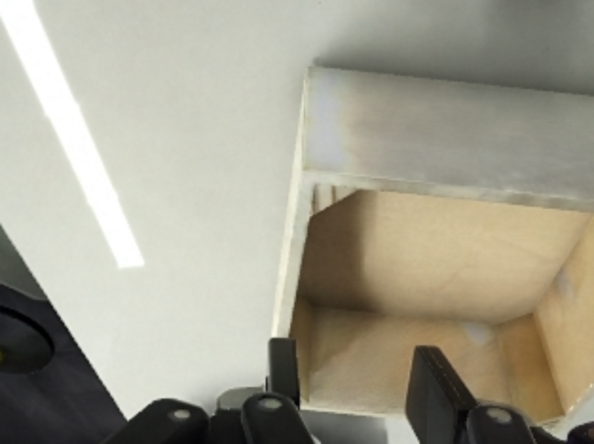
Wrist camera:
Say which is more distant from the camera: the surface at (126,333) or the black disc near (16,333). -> the black disc near (16,333)
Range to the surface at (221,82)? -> 22.5 centimeters
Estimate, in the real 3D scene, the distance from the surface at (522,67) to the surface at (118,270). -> 20.2 centimeters
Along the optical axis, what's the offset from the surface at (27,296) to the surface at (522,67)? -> -141.4 centimeters
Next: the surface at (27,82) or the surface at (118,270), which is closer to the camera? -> the surface at (27,82)
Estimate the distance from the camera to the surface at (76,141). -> 24.4 centimeters
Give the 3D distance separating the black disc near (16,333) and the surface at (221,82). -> 171.4 centimeters
